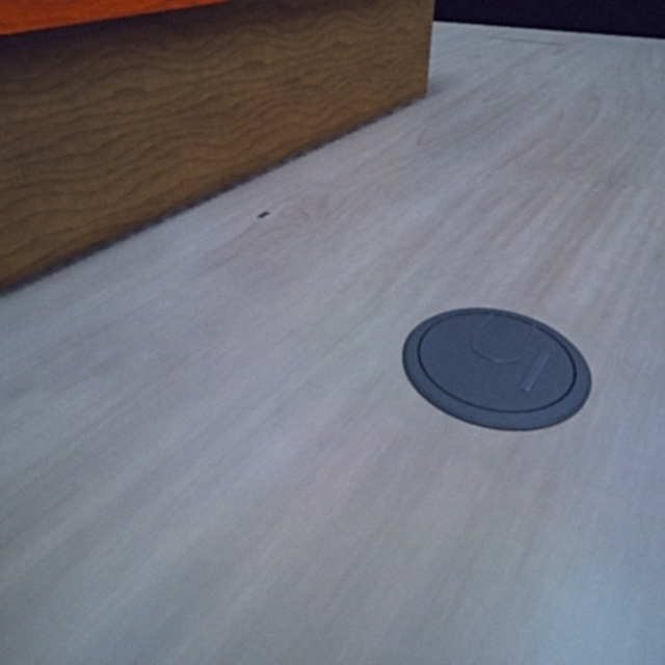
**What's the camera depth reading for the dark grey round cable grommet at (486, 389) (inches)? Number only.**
5.2

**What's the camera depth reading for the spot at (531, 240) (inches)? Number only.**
7.8

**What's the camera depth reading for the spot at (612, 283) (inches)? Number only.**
6.9

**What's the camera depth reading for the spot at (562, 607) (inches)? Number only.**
3.6

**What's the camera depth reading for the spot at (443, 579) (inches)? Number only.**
3.8

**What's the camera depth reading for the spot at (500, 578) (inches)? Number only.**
3.8

